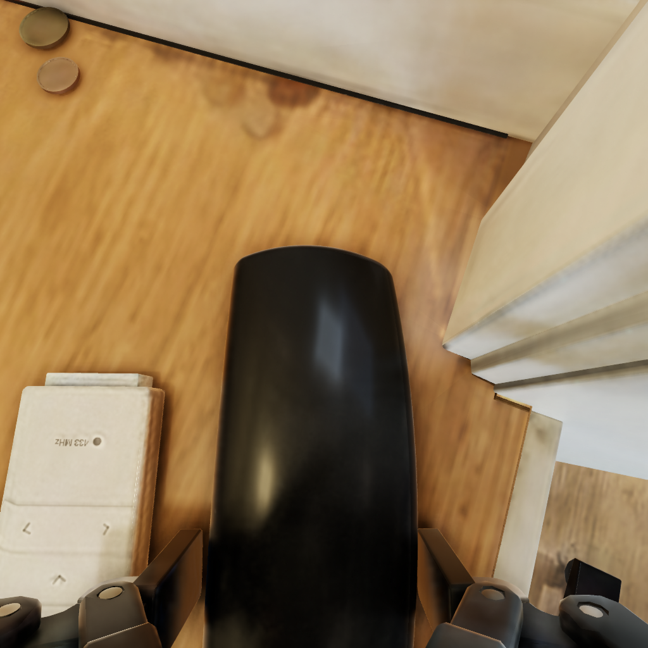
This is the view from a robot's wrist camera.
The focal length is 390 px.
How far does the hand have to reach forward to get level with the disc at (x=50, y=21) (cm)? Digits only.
1.9
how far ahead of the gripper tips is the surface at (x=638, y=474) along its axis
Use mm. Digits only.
82
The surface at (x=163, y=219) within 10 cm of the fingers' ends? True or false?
False
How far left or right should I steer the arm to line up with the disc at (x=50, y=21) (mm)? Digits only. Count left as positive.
123
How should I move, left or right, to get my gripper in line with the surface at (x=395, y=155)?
right
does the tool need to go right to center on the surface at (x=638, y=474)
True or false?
True
